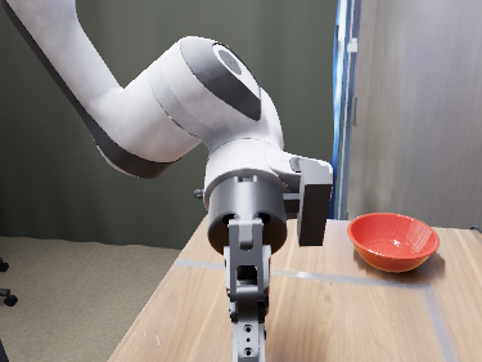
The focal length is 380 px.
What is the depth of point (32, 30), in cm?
37.3
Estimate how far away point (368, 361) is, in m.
0.522
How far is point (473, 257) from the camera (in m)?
0.740
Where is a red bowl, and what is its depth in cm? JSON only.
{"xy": [414, 241], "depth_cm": 75.8}
